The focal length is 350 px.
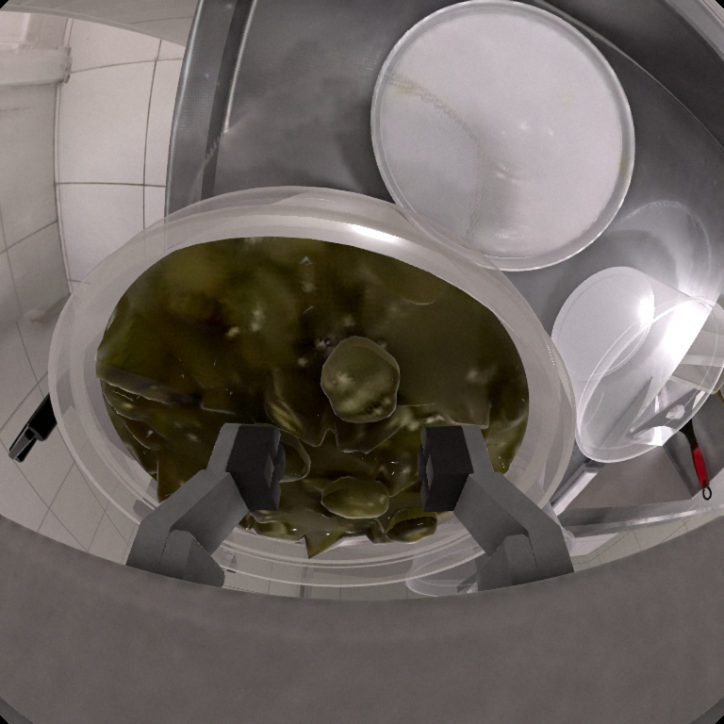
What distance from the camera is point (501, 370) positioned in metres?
0.107

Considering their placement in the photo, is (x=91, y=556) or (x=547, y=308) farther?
(x=547, y=308)

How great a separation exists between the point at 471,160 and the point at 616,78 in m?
0.129

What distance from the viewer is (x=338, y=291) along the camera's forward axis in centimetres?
9.2

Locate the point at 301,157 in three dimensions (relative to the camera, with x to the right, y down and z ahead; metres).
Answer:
(-0.039, -0.130, 0.194)

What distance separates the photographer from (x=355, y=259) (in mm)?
87

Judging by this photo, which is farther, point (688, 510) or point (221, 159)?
point (688, 510)

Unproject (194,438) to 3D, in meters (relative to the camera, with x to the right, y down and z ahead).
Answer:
(-0.069, 0.032, 0.130)

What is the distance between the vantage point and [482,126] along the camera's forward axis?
0.173m

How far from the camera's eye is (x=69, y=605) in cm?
3.5

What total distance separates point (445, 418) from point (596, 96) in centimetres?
23.8

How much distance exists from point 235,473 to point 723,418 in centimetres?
97.4

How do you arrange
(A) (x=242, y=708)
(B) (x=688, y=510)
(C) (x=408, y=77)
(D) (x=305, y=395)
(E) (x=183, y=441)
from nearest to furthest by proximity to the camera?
(A) (x=242, y=708) → (D) (x=305, y=395) → (E) (x=183, y=441) → (C) (x=408, y=77) → (B) (x=688, y=510)

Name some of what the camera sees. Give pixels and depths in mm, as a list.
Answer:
- white round lid (501, 143): 178 mm
- pickle slice (368, 383): 98 mm

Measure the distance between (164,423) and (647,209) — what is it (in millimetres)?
352

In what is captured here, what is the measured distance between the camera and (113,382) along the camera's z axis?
9.6cm

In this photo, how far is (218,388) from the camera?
113 millimetres

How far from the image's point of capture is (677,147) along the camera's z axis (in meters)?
0.160
